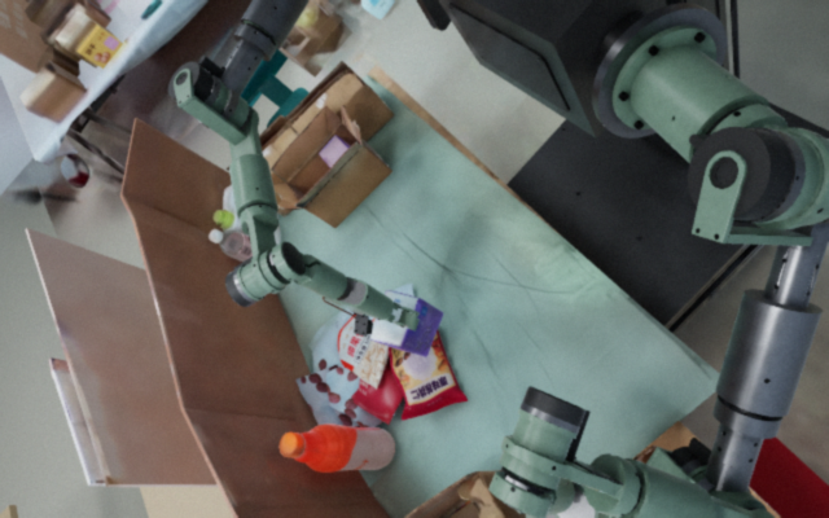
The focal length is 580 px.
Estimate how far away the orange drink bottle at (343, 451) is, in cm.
105.5
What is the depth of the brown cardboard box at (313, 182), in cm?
140.0
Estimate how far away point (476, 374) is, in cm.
121.6
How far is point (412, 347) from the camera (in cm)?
110.0
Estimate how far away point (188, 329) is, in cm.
115.2
